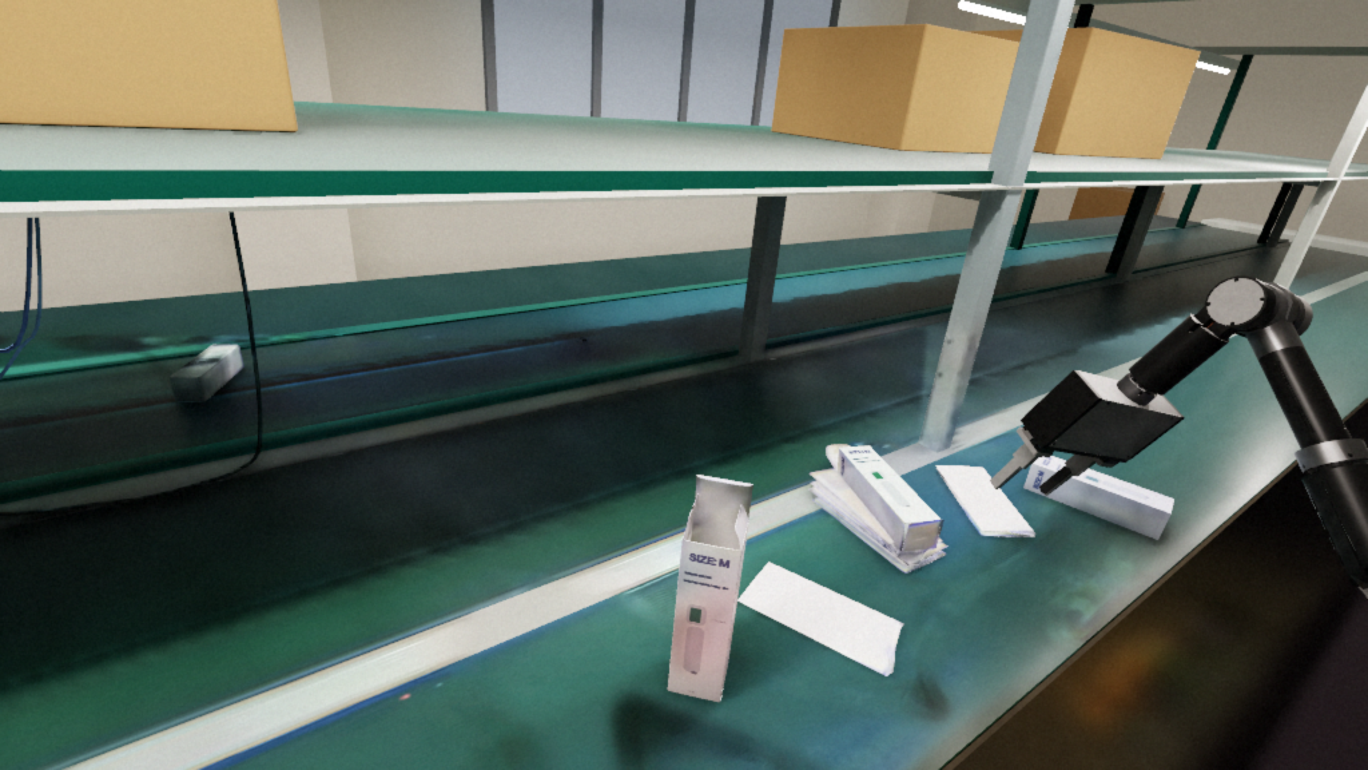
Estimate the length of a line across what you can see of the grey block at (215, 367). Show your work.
Physical size ≈ 13.8 cm
Endpoints: (175, 397), (240, 349)
Apparent size = √((240 - 175)² + (397 - 349)²) = 81 px
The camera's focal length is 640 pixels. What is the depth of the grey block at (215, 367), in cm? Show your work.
Distance from the camera = focal length · physical size / apparent size = 640 · 13.8 / 81 = 109.0 cm
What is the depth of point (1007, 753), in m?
1.39
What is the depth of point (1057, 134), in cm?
147.4
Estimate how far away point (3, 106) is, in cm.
50.5
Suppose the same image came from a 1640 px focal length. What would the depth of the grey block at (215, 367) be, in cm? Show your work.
Distance from the camera = focal length · physical size / apparent size = 1640 · 13.8 / 81 = 279.4 cm
